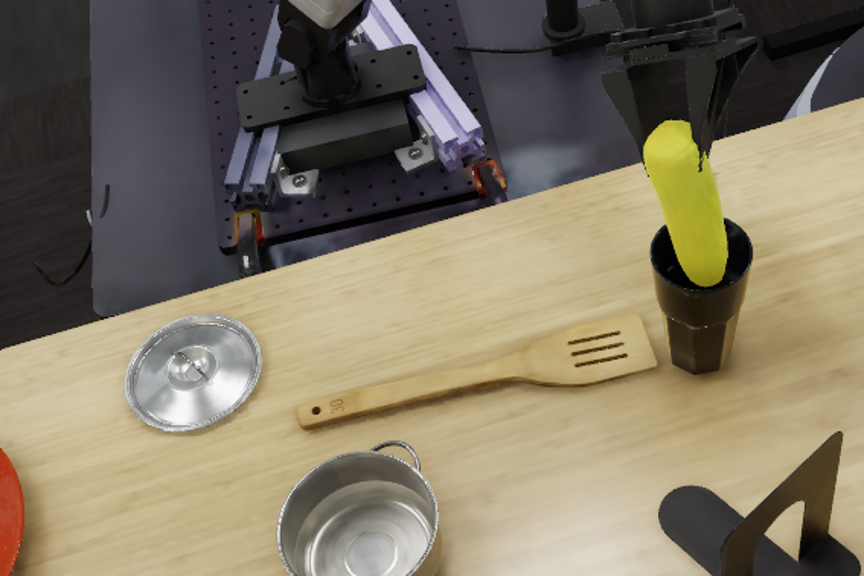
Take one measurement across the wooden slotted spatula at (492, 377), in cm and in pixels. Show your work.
True span ≈ 29.8 cm
Opposite edges: (300, 426), (648, 339)
Span in pixels = √((648 - 300)² + (426 - 339)²) = 359 px
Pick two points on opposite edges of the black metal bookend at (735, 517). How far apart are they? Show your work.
True span ≈ 13.1 cm
Opposite edges: (661, 527), (831, 505)
Span in pixels = √((831 - 661)² + (527 - 505)²) = 171 px
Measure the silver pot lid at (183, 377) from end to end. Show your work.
True span ≈ 12.1 cm
Opposite edges: (128, 405), (257, 340)
Span in pixels = √((257 - 128)² + (405 - 340)²) = 144 px
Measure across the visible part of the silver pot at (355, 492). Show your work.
True span ≈ 11.7 cm
Opposite edges: (282, 508), (437, 508)
Span in pixels = 437 - 282 = 155 px
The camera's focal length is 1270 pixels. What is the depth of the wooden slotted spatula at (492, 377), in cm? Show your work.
Depth = focal length × true span / span in pixels = 1270 × 29.8 / 359 = 105.4 cm
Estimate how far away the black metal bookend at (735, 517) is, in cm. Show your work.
Depth = focal length × true span / span in pixels = 1270 × 13.1 / 171 = 97.3 cm
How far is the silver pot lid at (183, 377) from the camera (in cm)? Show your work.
Depth = focal length × true span / span in pixels = 1270 × 12.1 / 144 = 106.7 cm
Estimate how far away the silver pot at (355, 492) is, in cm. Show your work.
Depth = focal length × true span / span in pixels = 1270 × 11.7 / 155 = 95.9 cm
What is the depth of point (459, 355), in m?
1.079
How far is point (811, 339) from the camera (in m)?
1.049
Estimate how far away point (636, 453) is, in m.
1.002
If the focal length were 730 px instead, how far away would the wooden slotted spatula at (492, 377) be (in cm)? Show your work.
Depth = focal length × true span / span in pixels = 730 × 29.8 / 359 = 60.6 cm
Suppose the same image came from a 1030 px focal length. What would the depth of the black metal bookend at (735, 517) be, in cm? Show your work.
Depth = focal length × true span / span in pixels = 1030 × 13.1 / 171 = 78.9 cm
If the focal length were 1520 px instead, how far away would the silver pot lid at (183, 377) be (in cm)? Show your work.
Depth = focal length × true span / span in pixels = 1520 × 12.1 / 144 = 127.7 cm
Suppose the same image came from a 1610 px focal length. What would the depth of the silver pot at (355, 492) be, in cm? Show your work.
Depth = focal length × true span / span in pixels = 1610 × 11.7 / 155 = 121.5 cm
